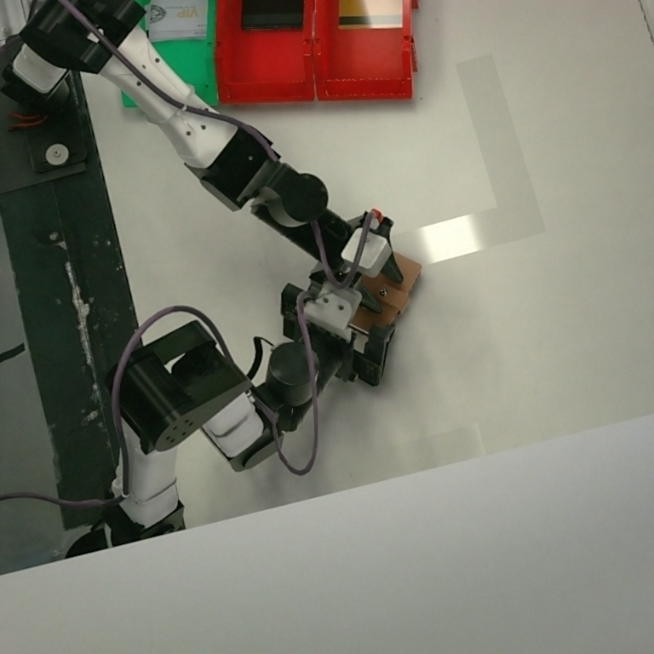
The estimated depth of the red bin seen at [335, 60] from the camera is 3.0 m.
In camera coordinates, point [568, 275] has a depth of 2.9 m.
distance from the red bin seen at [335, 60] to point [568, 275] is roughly 0.4 m
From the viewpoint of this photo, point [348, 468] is 2.8 m away.
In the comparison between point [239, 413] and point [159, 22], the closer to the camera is point [239, 413].
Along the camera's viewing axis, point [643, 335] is 2.8 m out.
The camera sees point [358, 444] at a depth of 2.8 m.
